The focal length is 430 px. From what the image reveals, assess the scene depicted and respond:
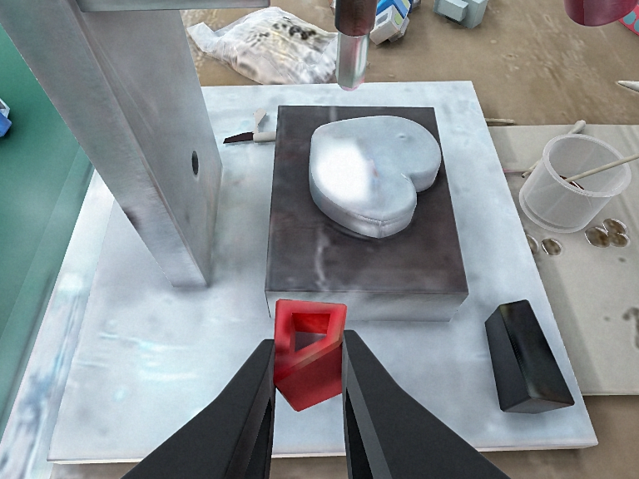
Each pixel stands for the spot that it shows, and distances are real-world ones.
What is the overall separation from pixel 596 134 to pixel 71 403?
30.2cm

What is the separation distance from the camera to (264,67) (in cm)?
28.0

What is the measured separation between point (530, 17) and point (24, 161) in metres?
0.366

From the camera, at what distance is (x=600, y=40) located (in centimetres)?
31.9

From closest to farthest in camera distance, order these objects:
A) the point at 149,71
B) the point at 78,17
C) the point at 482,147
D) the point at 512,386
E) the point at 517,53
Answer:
1. the point at 78,17
2. the point at 149,71
3. the point at 512,386
4. the point at 482,147
5. the point at 517,53

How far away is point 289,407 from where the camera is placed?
6.41 inches

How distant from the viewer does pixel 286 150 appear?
0.196 m

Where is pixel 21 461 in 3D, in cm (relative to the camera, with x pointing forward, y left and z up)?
(16.5, 11.5, -8.6)

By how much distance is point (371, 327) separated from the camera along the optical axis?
0.591ft

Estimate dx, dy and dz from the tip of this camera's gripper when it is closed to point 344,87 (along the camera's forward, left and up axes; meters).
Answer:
(0.022, -0.011, 0.079)

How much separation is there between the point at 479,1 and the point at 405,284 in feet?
0.811

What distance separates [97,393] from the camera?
0.537 feet

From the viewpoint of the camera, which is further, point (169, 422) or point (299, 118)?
point (299, 118)

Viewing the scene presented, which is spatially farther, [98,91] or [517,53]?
[517,53]

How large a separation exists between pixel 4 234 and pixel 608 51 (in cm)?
40.3

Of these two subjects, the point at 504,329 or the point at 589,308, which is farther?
the point at 589,308

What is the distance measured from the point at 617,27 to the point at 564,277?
9.34 inches

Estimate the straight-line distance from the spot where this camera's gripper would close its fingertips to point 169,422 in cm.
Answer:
7.6

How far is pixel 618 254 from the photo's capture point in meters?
0.216

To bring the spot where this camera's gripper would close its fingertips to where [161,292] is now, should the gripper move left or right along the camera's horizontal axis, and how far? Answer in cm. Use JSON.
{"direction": "left", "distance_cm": 6.5}

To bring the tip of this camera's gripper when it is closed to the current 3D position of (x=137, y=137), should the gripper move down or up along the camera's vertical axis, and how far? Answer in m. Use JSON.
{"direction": "up", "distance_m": 0.058}

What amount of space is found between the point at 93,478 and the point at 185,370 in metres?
0.052

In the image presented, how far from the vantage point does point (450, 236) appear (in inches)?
6.80

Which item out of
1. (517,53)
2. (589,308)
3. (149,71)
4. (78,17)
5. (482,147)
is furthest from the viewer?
(517,53)

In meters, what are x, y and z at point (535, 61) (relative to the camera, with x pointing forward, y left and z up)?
(0.305, -0.150, 0.124)

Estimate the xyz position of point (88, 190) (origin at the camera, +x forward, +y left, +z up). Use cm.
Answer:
(23.7, 12.7, 2.7)

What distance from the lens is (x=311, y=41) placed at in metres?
0.284
